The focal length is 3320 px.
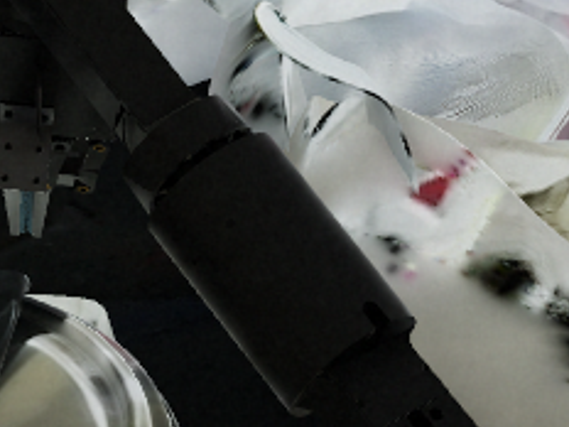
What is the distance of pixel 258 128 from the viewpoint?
1847 mm

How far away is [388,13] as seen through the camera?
70.98 inches

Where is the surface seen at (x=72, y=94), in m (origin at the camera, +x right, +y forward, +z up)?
(-0.106, 1.654, 0.059)

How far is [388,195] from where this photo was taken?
5.431 feet

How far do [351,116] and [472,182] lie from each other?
0.07 m

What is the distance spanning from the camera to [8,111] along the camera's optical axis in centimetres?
166.7

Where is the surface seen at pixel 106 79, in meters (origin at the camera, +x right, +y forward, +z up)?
(-0.077, 1.430, 0.058)

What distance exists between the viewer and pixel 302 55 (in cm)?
161.3

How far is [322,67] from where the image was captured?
1610 mm

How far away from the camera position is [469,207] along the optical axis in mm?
1641

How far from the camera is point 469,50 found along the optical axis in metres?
1.81

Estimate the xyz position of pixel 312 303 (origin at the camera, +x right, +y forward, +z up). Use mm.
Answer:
(12, 1378, -37)

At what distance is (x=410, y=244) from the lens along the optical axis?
1.65 m
